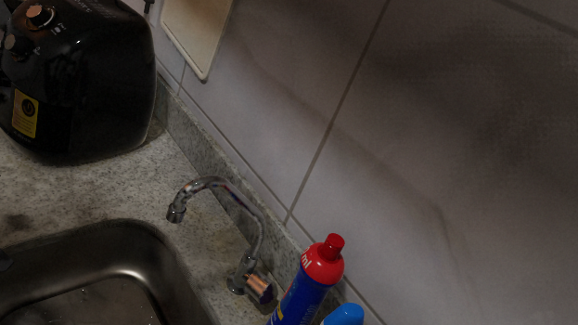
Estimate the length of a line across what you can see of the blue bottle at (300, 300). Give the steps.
Physical size ~ 5.5 cm
Opposite edges: (285, 291), (318, 310)
Size in the image = sqrt((318 - 285)**2 + (310 - 291)**2) = 38 px
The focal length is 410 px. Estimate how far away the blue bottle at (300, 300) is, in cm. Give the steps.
Depth = focal length * physical size / size in the image = 410 * 5.5 / 38 = 59.3 cm
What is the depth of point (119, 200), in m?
0.794
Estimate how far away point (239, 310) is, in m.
0.687
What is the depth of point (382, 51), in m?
0.572
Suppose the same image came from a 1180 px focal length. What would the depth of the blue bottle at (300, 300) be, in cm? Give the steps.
Depth = focal length * physical size / size in the image = 1180 * 5.5 / 38 = 170.8 cm
